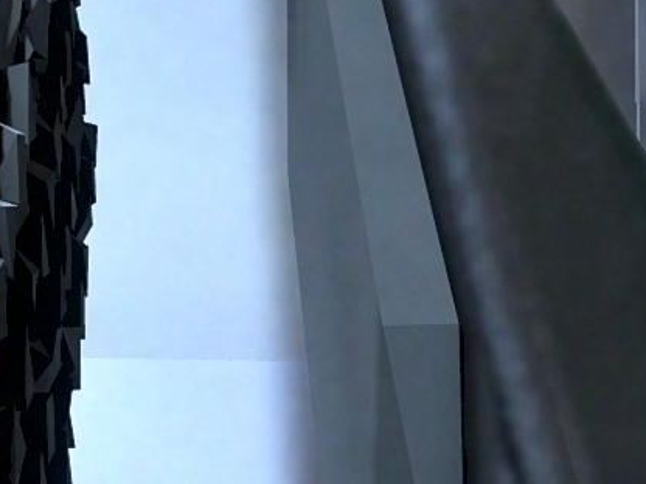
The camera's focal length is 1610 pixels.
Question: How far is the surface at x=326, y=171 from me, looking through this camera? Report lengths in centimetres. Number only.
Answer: 6.2

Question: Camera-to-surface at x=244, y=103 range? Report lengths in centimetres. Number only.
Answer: 26.7

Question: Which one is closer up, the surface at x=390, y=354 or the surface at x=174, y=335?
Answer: surface at x=390, y=354

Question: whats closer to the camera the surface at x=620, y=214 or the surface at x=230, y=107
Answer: surface at x=620, y=214

